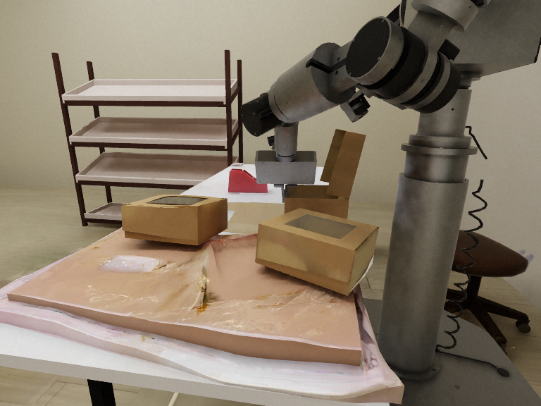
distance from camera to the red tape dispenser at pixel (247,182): 117 centimeters.
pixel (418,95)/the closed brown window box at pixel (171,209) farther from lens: The closed brown window box at pixel (171,209).
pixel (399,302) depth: 80 centimeters.
